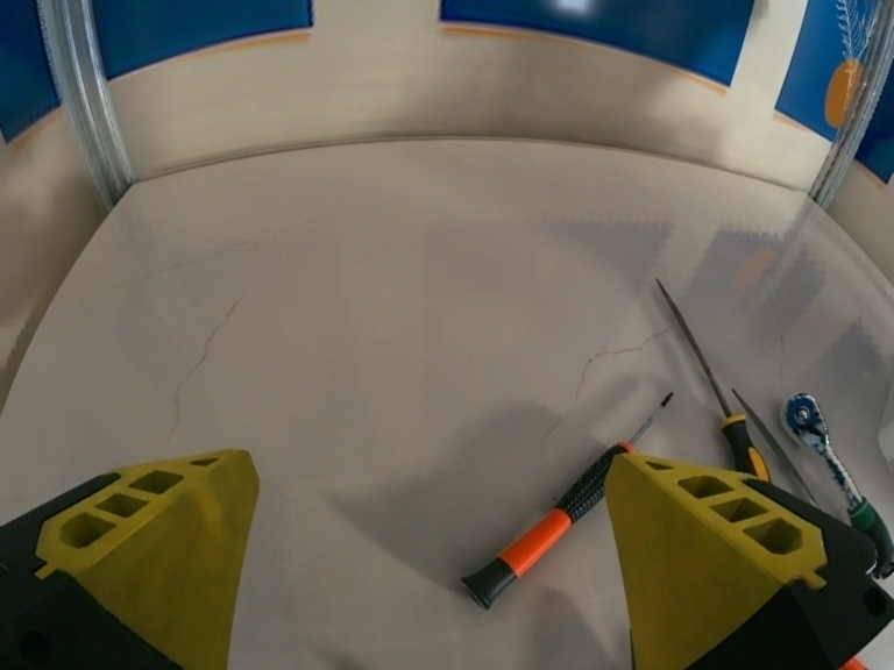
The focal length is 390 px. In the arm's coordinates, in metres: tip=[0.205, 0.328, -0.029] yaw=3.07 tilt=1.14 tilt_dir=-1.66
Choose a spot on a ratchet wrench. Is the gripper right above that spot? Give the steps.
Ratchet wrench: at (802, 412)
Spot straight below the gripper: (426, 523)
Error right in the picture ≈ 0.224 m
Error up in the picture ≈ 0.032 m
Picture right, in the arm's axes = (cos(yaw), sin(yaw)) = (cos(3.07), sin(3.07)) = (-0.997, 0.072)
Picture up, in the arm's axes = (-sin(yaw), cos(yaw)) = (-0.072, -0.997)
Move = error right × picture right + error up × picture up = 0.224 × (-0.997, 0.072) + 0.032 × (-0.072, -0.997) = (-0.226, -0.016) m
New position = tip + move = (0.205, 0.328) + (-0.226, -0.016) = (-0.021, 0.312) m
Distance to move = √((-0.226)² + (-0.016)²) = 0.227 m
Lined up (within 0.02 m)? 0.227 ≥ 0.02, so no
